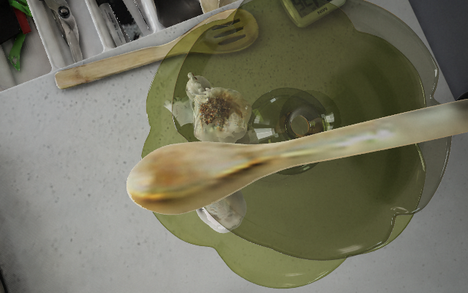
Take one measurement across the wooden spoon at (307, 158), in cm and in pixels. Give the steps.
Physical size ≈ 22.5 cm
Endpoints: (126, 186), (437, 139)
Size in pixels = sqrt((437 - 126)^2 + (186 - 139)^2) = 315 px
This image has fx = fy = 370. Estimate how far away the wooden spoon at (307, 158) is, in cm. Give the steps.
Distance = focal length * physical size / size in pixels = 370 * 22.5 / 315 = 26.4 cm
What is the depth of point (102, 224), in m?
0.488
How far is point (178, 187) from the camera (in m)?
0.253
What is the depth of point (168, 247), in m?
0.488
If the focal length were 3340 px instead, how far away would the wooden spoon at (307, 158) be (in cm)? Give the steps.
Distance = focal length * physical size / size in pixels = 3340 * 22.5 / 315 = 238.6 cm
